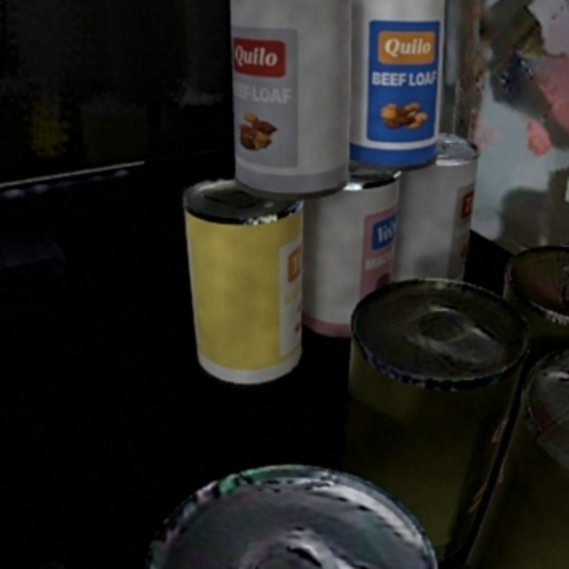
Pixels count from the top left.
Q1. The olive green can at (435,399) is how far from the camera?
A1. 150 millimeters.

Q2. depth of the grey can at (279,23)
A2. 210 millimeters.

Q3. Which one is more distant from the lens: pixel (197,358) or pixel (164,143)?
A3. Pixel (164,143).

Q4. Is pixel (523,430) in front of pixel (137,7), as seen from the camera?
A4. Yes.

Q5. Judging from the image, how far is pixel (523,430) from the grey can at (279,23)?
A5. 167 millimeters.

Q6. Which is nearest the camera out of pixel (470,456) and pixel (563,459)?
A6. Pixel (563,459).

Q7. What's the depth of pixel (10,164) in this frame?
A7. 295 millimeters.

